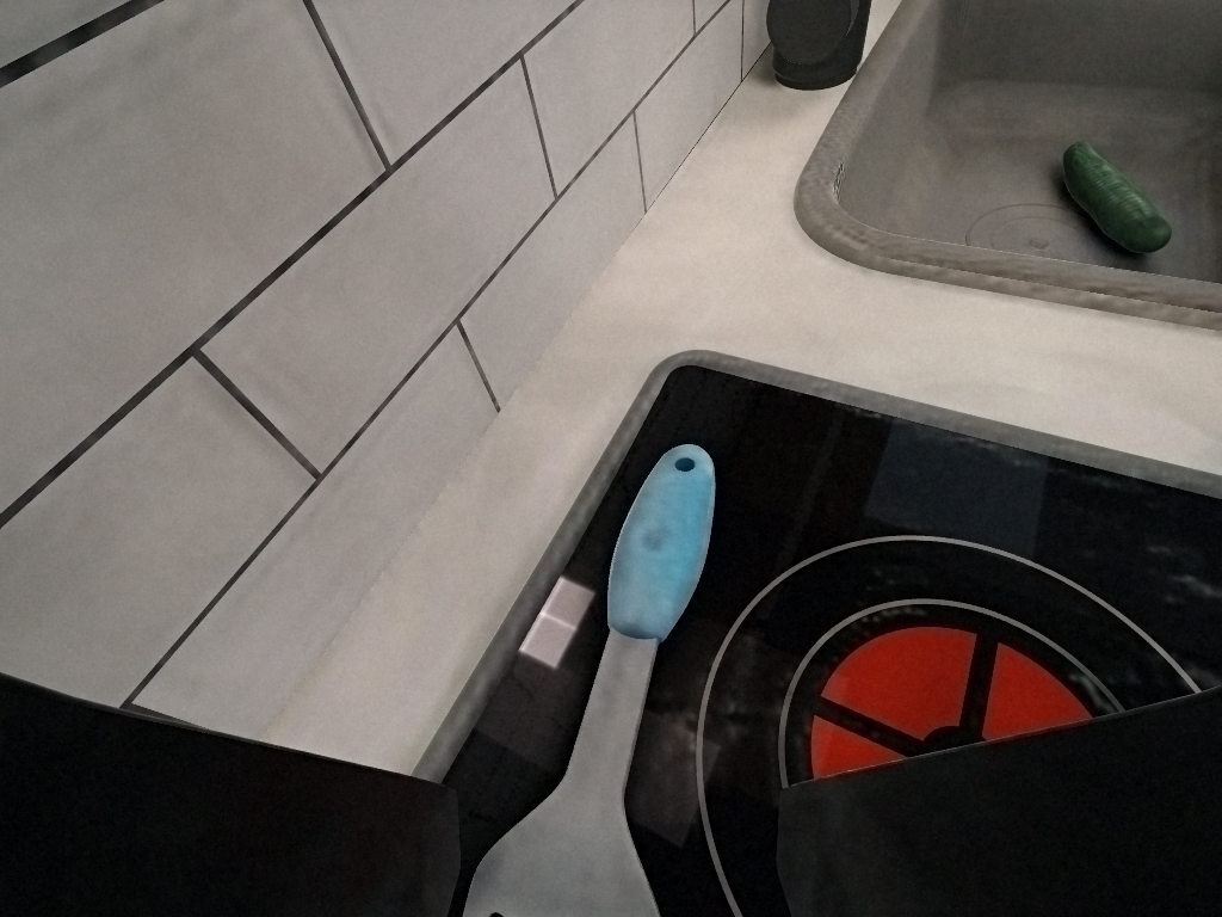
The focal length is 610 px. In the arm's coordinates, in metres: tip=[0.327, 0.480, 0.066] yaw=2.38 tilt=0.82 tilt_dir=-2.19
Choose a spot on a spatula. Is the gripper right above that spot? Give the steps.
Spatula: at (662, 562)
Where the gripper would land: (647, 843)
Offset right in the image ≈ 0.007 m
Offset up in the image ≈ 0.048 m
Image right, in the arm's axes = (cos(yaw), sin(yaw)) = (cos(2.38), sin(2.38)) = (-0.724, 0.690)
Image up, in the arm's axes = (-sin(yaw), cos(yaw)) = (-0.690, -0.724)
Move = offset right × image right + offset up × image up = 0.007 × (-0.724, 0.690) + 0.048 × (-0.690, -0.724) = (-0.038, -0.030) m
New position = tip + move = (0.327, 0.480) + (-0.038, -0.030) = (0.289, 0.450) m
Distance to move = √((-0.038)² + (-0.030)²) = 0.048 m
Lined up (within 0.02 m)? 0.048 ≥ 0.02, so no
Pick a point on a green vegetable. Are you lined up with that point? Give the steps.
Green vegetable: at (1121, 213)
Where the gripper would land: (647, 843)
Offset right in the image ≈ 0.206 m
Offset up in the image ≈ 0.228 m
Image right, in the arm's axes = (cos(yaw), sin(yaw)) = (cos(2.38), sin(2.38)) = (-0.724, 0.690)
Image up, in the arm's axes = (-sin(yaw), cos(yaw)) = (-0.690, -0.724)
Move = offset right × image right + offset up × image up = 0.206 × (-0.724, 0.690) + 0.228 × (-0.690, -0.724) = (-0.306, -0.023) m
New position = tip + move = (0.327, 0.480) + (-0.306, -0.023) = (0.021, 0.457) m
Distance to move = √((-0.306)² + (-0.023)²) = 0.307 m
Lined up (within 0.02 m)? 0.307 ≥ 0.02, so no
